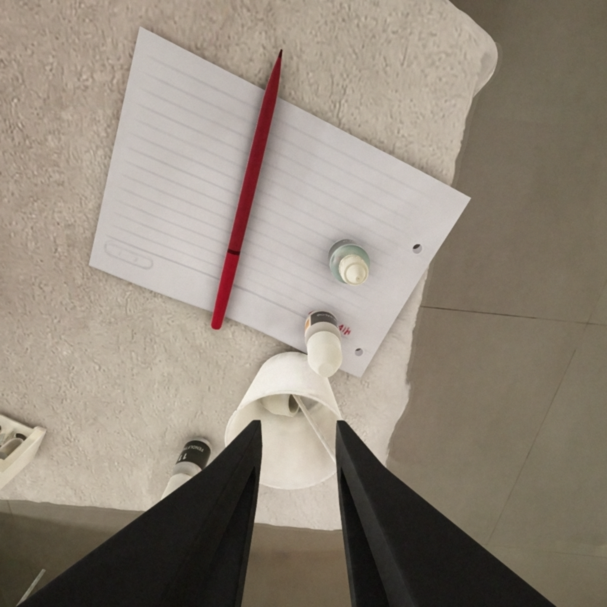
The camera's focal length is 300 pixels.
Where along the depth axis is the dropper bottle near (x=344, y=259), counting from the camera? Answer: approximately 154 millimetres
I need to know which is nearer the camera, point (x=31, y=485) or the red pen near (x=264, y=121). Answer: the red pen near (x=264, y=121)
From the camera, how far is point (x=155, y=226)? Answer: approximately 186 millimetres
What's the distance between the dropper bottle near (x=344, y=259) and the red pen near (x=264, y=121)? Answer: approximately 86 millimetres
